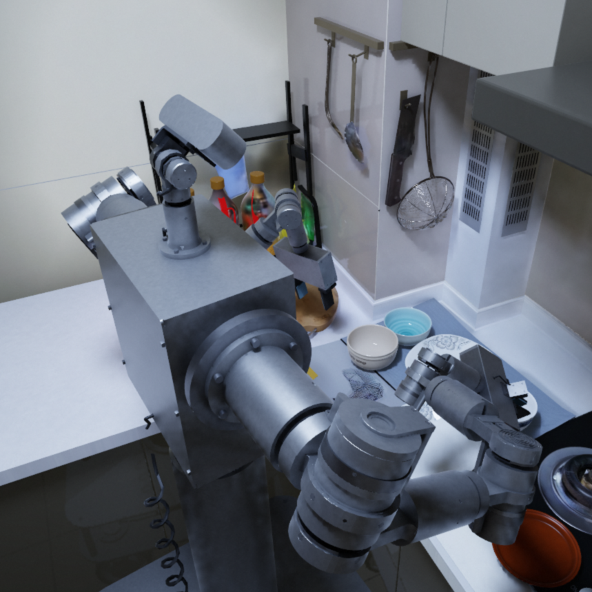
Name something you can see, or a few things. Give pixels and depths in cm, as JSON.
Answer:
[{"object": "big spoon", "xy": [354, 140], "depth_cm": 139.6}, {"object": "teal bowl", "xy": [409, 327], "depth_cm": 157.4}, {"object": "burner ring", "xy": [582, 496], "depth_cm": 110.3}, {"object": "hanging wire strainer", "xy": [442, 216], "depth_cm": 145.1}, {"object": "cream bowl", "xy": [366, 346], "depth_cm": 152.5}, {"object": "reddish-brown plate", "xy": [542, 560], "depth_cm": 103.5}]

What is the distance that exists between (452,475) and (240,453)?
297 mm

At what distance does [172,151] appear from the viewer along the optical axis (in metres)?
0.738

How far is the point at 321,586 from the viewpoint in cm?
144.6

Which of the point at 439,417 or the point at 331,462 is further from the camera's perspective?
the point at 439,417

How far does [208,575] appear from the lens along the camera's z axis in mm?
1137

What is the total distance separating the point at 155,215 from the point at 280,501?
102.1cm

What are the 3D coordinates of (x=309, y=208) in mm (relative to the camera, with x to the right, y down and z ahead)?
(38, -250, 1724)

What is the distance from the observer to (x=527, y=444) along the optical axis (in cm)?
78.5

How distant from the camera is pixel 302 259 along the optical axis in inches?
54.89

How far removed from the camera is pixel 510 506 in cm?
78.6

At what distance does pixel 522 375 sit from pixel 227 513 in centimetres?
78.7

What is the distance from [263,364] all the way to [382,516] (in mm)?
213

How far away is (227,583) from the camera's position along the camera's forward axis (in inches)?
44.67

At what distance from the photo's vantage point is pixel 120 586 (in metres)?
1.472

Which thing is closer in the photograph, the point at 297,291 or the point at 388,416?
the point at 388,416

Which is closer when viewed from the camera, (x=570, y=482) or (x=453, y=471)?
(x=453, y=471)

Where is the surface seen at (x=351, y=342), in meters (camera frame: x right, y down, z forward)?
(0.137, 0.116, 1.502)
